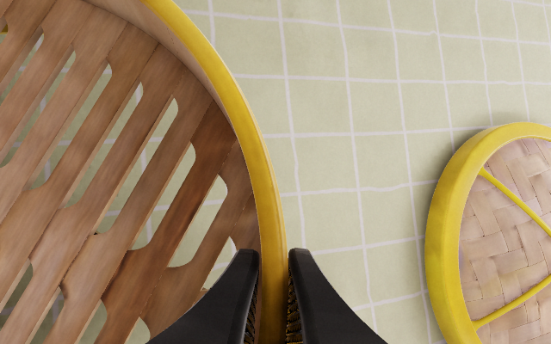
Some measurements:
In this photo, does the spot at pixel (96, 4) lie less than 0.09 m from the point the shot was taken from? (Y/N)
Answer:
N
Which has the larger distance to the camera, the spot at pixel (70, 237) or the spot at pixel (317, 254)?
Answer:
The spot at pixel (317, 254)
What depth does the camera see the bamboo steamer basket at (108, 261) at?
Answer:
0.14 m
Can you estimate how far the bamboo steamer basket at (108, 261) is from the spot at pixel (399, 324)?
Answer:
0.22 m
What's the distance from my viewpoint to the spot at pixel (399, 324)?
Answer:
0.28 m
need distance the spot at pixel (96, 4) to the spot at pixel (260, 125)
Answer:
0.13 m
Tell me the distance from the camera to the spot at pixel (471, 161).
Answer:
0.30 m
